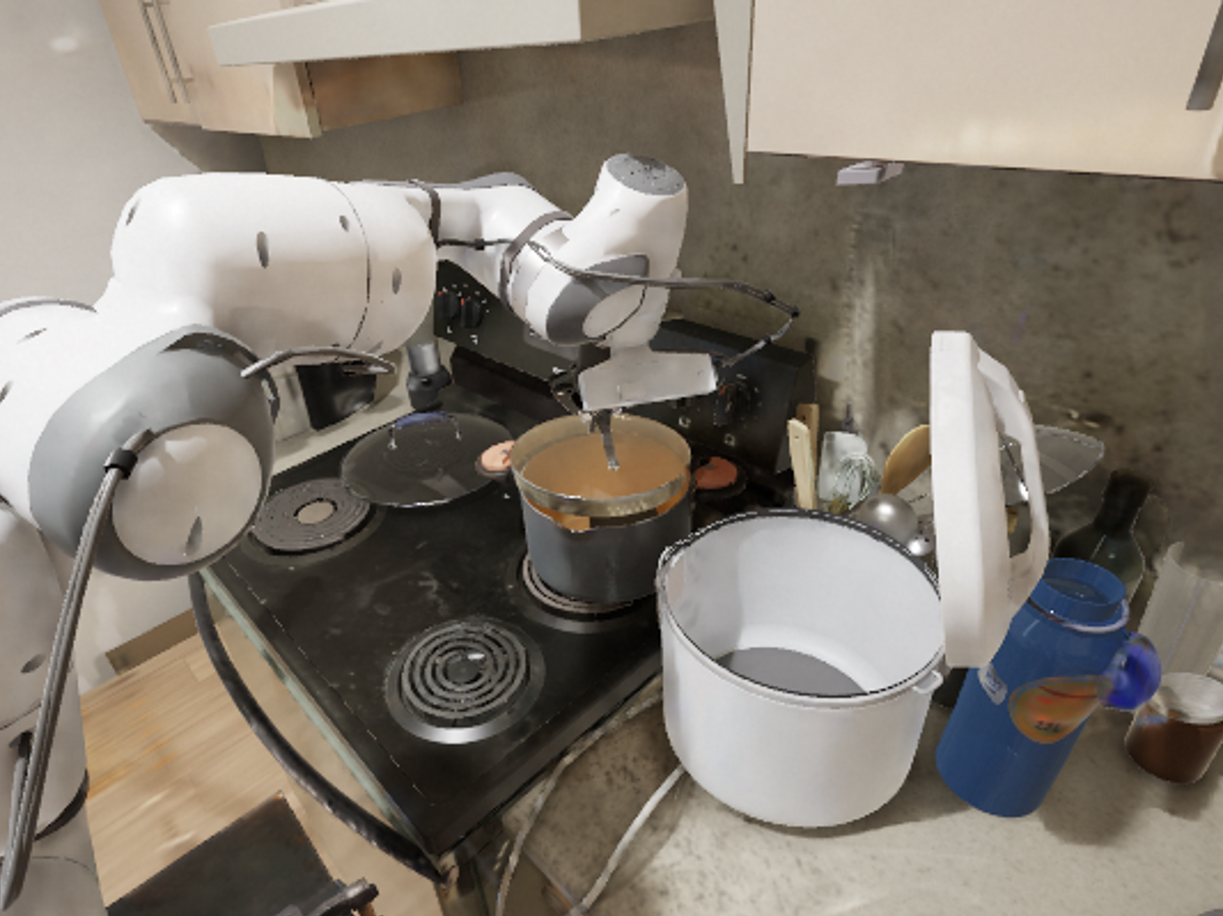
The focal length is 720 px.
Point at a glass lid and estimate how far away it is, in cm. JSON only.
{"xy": [402, 460], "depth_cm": 122.9}
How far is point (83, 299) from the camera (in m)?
1.85
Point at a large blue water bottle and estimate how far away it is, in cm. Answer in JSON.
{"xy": [1086, 643], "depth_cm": 57.5}
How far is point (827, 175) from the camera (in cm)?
83.9
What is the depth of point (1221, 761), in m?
0.73
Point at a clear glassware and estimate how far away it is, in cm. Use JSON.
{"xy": [1203, 627], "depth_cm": 69.6}
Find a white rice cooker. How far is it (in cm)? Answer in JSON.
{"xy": [843, 591], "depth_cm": 83.6}
